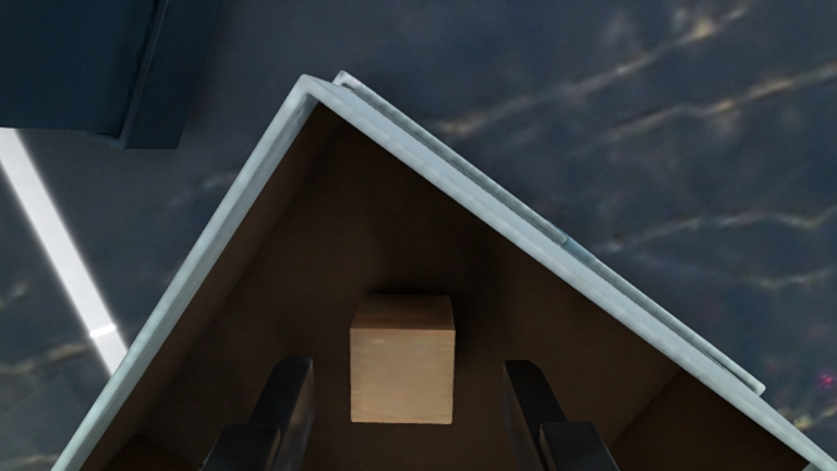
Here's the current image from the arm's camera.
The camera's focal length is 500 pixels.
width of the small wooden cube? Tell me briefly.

Around 2.9 centimeters across.

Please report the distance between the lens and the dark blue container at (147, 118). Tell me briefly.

About 13.5 centimeters.

